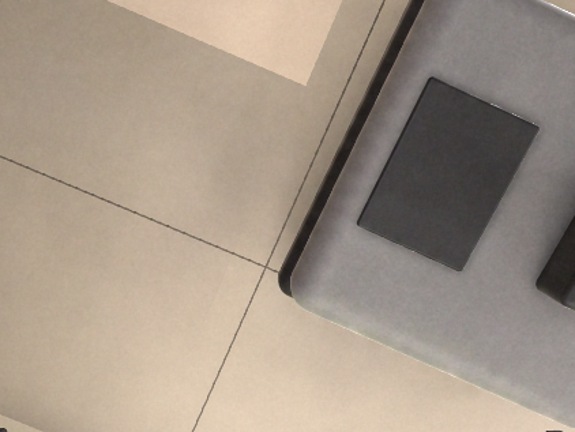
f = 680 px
Q: Find the depth of point <562, 326>.
A: about 35.8 inches
Q: what is distance of point <252, 355> to the camera
A: about 43.5 inches
Q: If I'm looking through this camera, how far away is point <17, 374>?
A: about 42.9 inches
Q: Which is at a greater distance from the camera, point <517, 240> or point <19, 394>?
A: point <19, 394>
Q: Give me the range from the camera to point <346, 179>.
A: about 35.0 inches
Q: Depth to point <468, 209>, please.
A: about 34.4 inches
Q: Estimate, in the real 3D scene, the distance from point <468, 209> to point <562, 326>.
A: about 8.0 inches
